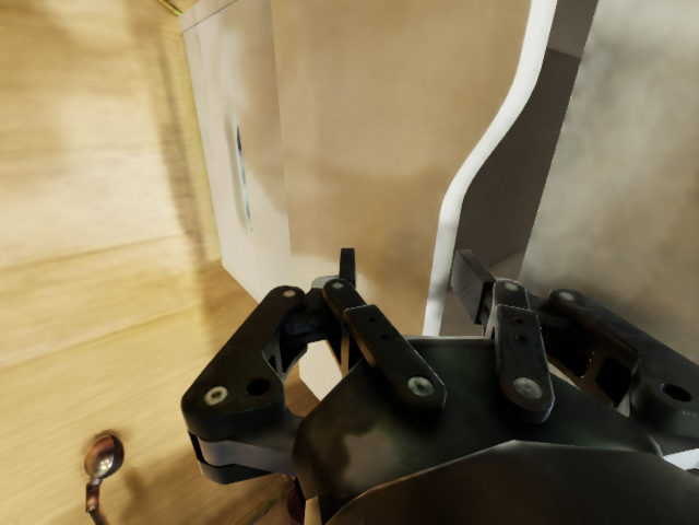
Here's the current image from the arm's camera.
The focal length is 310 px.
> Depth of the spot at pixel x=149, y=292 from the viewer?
About 51.0 centimeters.
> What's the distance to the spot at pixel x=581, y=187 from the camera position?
About 11.8 centimeters.
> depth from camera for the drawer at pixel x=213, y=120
About 40.3 centimeters.
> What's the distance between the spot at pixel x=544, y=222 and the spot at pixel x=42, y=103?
About 52.2 centimeters.
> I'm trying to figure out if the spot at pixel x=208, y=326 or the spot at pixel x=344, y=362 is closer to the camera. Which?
The spot at pixel x=344, y=362.
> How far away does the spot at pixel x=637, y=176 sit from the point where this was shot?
About 10.5 centimeters.
